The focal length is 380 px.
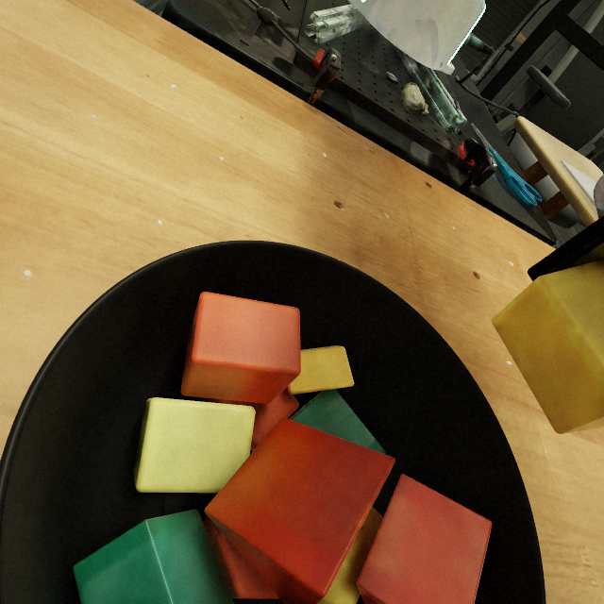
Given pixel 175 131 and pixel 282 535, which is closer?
pixel 282 535

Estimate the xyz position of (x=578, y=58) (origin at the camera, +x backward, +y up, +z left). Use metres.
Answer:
(-1.490, 0.950, -1.074)

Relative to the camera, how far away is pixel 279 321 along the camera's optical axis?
0.139m

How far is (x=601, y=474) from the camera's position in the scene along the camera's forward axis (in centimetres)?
29.3

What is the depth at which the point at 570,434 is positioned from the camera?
0.303m

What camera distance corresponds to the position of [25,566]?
0.086 meters

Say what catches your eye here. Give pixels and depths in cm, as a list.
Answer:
- red block (243, 340): 13.0 cm
- pale yellow block (185, 439): 12.2 cm

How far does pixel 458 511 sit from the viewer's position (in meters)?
0.135

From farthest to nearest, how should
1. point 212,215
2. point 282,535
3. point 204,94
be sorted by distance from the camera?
point 204,94 > point 212,215 > point 282,535

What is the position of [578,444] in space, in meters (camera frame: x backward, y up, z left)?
(-0.301, -0.112, -0.218)

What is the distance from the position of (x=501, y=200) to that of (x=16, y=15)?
1.849 feet

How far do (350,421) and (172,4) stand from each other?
440 mm

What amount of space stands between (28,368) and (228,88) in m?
0.299

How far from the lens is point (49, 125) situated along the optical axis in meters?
0.224

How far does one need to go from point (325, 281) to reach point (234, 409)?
0.249 ft

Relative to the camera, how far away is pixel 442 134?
21.22 inches

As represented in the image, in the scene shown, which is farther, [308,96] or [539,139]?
[539,139]

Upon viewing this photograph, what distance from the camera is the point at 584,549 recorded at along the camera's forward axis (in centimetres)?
24.1
